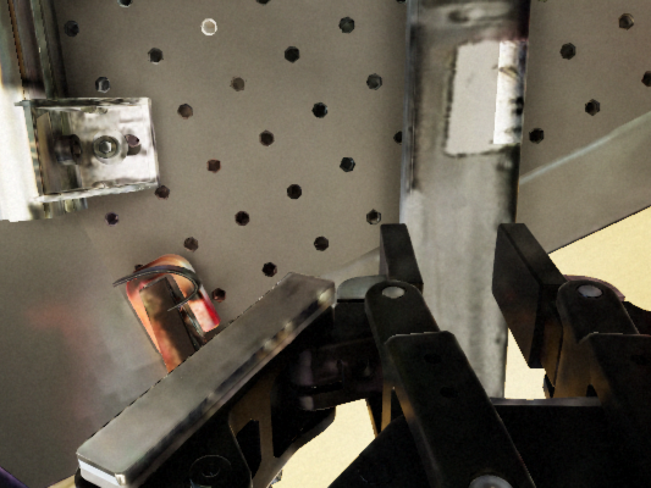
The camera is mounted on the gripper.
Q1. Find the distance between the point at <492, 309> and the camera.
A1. roughly 241 millimeters

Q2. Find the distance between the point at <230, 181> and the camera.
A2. roughly 263 millimeters

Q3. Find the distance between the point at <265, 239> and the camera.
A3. roughly 267 millimeters

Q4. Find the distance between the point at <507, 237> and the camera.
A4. roughly 158 millimeters

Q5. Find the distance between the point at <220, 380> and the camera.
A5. roughly 95 millimeters

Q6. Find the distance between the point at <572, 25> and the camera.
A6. roughly 251 millimeters

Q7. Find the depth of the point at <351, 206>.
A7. roughly 264 millimeters

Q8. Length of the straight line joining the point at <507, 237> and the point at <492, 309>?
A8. roughly 89 millimeters

